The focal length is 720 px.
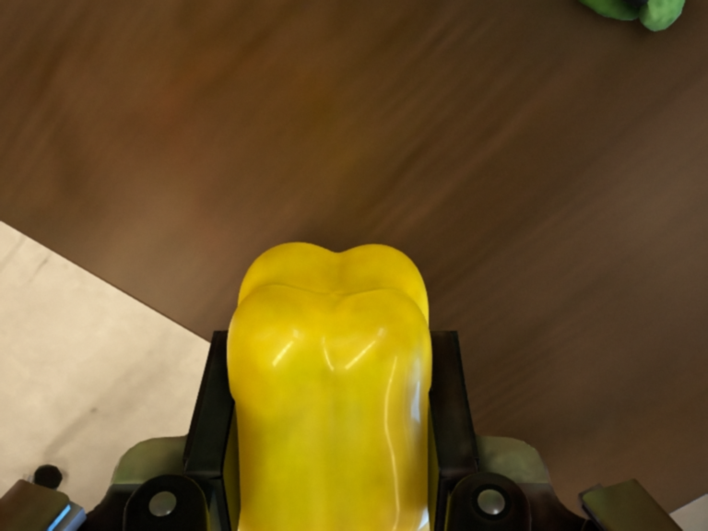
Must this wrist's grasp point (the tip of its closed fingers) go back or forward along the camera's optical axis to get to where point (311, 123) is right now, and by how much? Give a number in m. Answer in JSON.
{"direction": "forward", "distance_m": 0.021}

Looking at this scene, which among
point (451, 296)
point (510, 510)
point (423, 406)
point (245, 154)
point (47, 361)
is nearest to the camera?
point (510, 510)

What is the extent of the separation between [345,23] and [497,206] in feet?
0.207

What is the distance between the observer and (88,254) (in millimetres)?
196

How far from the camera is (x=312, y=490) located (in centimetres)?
13.1

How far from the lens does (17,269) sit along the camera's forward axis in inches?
42.26

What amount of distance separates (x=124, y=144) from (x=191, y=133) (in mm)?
17

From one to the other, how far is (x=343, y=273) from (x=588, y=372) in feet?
0.404

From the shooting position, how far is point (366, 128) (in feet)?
0.576

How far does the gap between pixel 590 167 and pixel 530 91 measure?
28 mm

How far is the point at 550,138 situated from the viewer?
17.8 centimetres

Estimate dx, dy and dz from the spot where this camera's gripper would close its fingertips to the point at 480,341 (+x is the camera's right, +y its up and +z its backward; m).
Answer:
(0.043, -0.003, -0.065)

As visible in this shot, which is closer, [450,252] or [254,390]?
[254,390]

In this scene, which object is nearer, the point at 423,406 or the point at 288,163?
the point at 423,406

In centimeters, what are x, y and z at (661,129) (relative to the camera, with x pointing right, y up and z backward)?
(7.6, 3.4, -17.7)

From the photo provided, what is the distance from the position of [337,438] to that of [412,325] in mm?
24

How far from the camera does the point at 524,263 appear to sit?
20.1 centimetres

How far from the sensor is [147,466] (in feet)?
0.398

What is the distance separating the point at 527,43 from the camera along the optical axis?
0.164 metres

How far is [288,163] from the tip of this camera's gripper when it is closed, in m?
0.055

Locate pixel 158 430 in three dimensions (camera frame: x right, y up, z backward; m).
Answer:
(-0.356, -0.301, -1.300)

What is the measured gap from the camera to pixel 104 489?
1403 millimetres

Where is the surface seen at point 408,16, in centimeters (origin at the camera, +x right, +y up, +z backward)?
(1.2, 5.6, -15.9)

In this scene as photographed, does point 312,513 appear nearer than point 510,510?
No

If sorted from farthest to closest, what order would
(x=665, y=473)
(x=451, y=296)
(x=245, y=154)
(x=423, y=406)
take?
1. (x=665, y=473)
2. (x=451, y=296)
3. (x=245, y=154)
4. (x=423, y=406)

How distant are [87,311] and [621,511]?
1.121 m

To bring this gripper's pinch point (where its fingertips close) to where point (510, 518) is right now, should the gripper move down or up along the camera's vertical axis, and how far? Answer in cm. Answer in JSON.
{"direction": "down", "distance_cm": 1.8}
